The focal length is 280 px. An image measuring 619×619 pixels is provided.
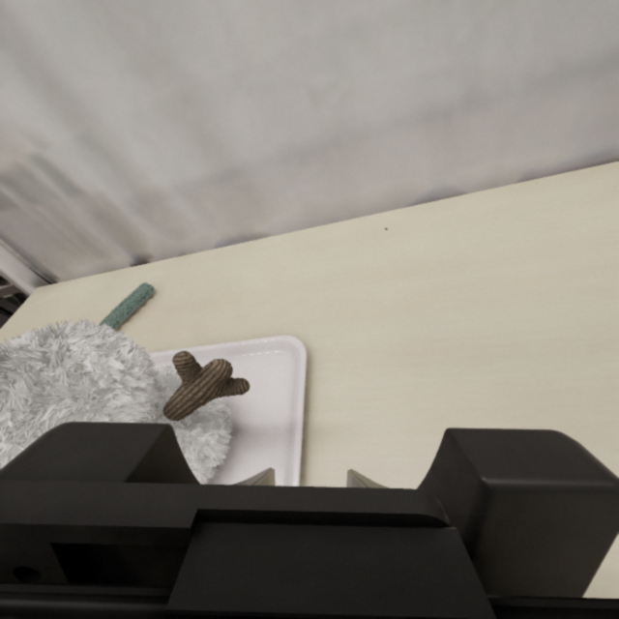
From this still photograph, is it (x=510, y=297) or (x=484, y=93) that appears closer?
(x=510, y=297)

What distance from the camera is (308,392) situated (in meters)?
0.29

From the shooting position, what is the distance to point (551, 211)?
0.34m

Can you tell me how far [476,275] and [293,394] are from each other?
24.1cm

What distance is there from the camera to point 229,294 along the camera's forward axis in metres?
0.42

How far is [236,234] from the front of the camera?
0.53 m

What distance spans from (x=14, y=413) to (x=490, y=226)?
46.1 centimetres

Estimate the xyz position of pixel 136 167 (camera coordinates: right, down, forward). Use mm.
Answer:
(-268, -220, 439)

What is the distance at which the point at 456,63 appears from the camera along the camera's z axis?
325 millimetres

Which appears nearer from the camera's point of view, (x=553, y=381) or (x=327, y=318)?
(x=553, y=381)

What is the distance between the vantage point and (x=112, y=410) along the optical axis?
167 millimetres

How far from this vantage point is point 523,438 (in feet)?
0.14

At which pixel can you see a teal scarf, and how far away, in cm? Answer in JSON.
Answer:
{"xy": [132, 305], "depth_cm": 45.9}

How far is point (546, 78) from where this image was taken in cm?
33.1

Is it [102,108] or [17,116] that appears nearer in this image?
[102,108]

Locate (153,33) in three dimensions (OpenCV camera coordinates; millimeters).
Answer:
(-175, -310, 317)

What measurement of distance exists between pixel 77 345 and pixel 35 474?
0.553ft

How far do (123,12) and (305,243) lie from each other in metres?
0.32
